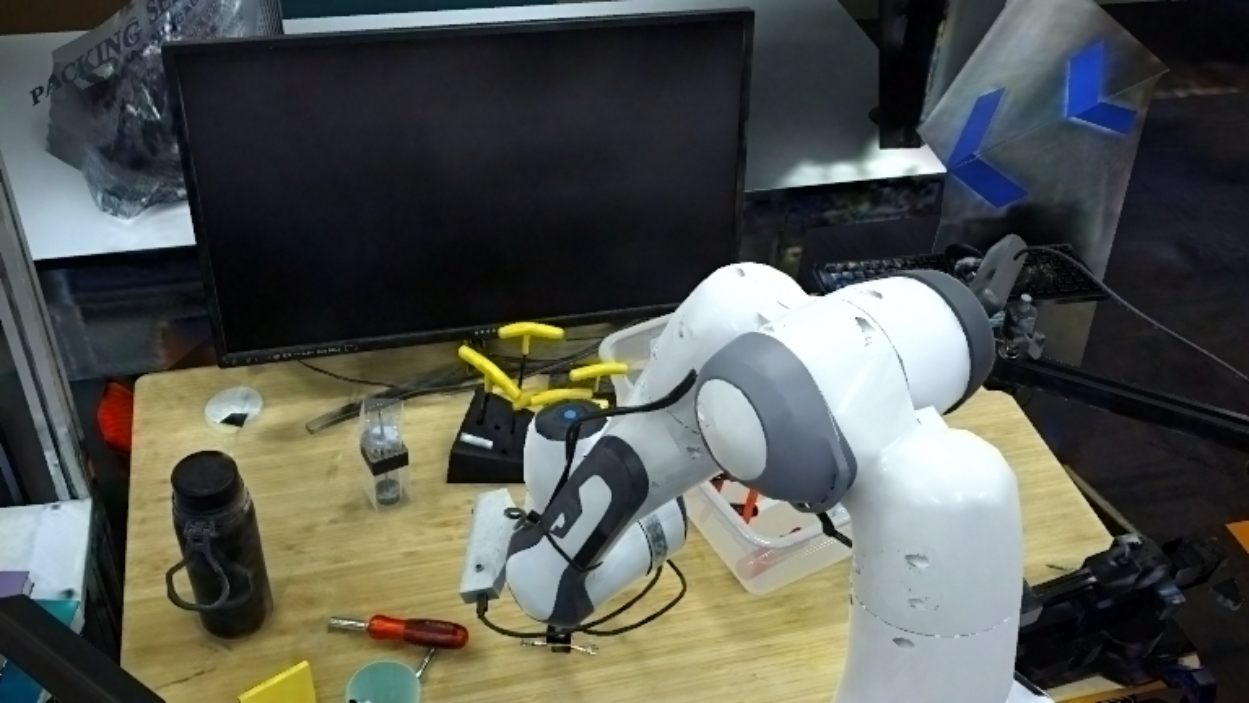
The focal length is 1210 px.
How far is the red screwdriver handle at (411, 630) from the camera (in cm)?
143.6
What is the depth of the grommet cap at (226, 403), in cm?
164.2
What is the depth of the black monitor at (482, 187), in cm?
156.3
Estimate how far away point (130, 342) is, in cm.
211.3
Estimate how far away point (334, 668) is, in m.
1.346
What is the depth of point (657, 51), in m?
1.536
